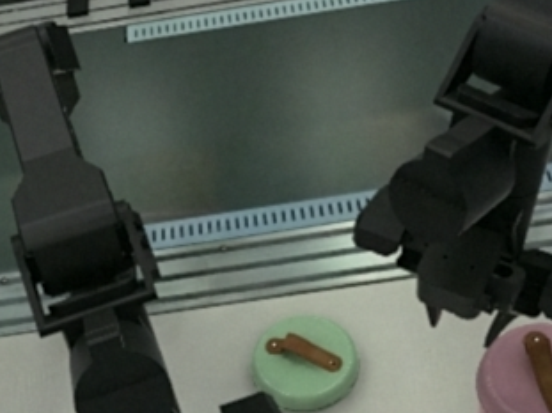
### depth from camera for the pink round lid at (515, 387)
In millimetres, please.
850

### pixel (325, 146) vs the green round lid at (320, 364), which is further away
pixel (325, 146)

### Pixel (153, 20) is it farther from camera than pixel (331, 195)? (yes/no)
Yes.

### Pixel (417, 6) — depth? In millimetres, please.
1447

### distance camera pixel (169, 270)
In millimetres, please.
1178

